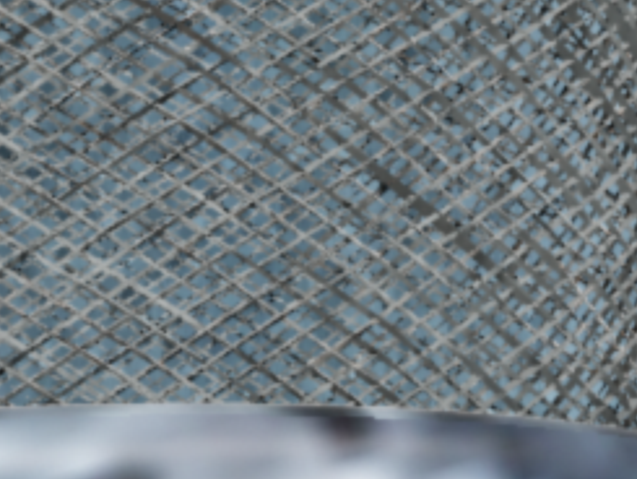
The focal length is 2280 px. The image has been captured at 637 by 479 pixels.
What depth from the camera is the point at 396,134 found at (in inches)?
7.98

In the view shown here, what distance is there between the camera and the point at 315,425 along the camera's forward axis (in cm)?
11.5

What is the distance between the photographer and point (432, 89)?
124mm

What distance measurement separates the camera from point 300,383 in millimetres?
198

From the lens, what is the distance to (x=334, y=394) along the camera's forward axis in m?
0.191

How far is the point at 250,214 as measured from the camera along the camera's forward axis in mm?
197

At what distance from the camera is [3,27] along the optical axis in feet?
0.650

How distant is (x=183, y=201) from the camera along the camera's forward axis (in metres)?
0.197
